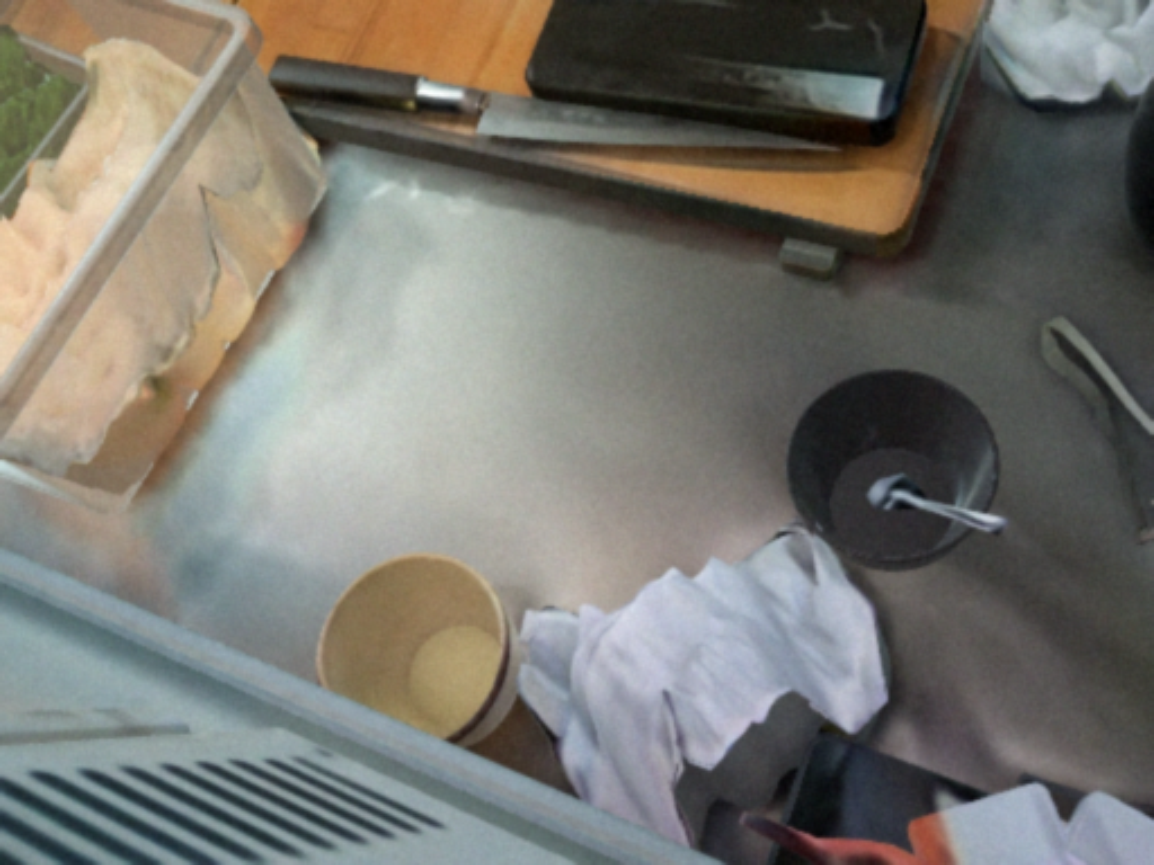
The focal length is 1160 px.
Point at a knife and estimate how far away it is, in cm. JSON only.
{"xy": [496, 111], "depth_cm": 71.5}
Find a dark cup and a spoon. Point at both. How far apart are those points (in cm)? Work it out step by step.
Dark cup: at (898, 429), depth ≈ 60.6 cm
Spoon: at (893, 489), depth ≈ 59.0 cm
Difference in the image plane ≈ 3.2 cm
Depth difference = 60.6 - 59.0 = 1.6 cm
Total distance = √(difference in the image plane² + depth difference²) = √(3.2² + 1.6²) = 3.6 cm
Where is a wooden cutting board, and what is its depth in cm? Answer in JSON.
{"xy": [817, 185], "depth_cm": 65.2}
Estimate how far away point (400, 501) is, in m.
0.69
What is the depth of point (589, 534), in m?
0.65
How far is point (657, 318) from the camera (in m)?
0.69
